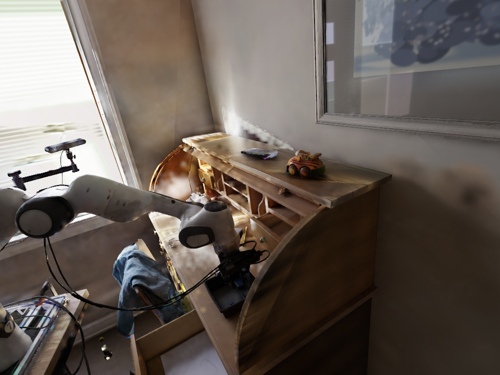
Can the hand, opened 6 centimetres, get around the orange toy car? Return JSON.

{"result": false}

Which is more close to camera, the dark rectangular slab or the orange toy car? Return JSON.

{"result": "orange toy car"}

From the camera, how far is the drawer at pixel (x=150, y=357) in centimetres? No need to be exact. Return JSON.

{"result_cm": 93}

